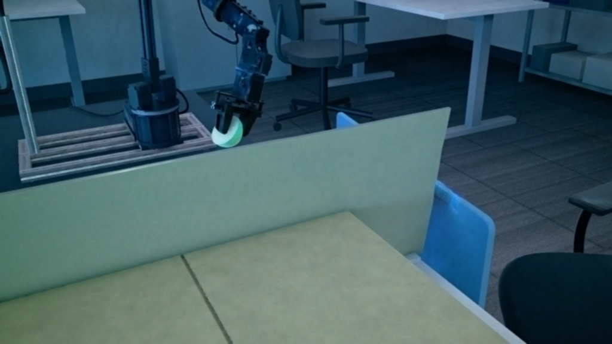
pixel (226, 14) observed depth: 36.2 inches
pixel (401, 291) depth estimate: 25.2 inches
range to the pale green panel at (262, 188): 28.6 inches
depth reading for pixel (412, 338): 22.4 inches
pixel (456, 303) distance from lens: 24.4 inches
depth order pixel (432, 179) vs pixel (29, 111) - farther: pixel (29, 111)
